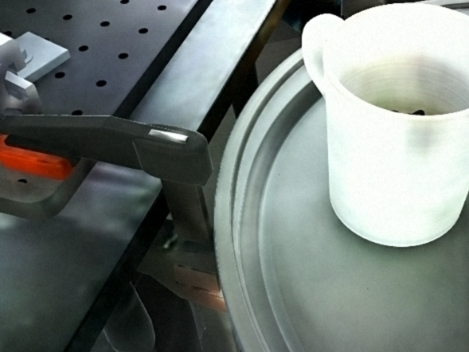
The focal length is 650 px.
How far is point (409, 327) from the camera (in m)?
0.27
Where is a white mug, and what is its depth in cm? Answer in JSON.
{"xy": [406, 47], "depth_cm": 28.9}
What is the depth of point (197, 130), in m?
0.34
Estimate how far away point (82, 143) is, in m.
0.29
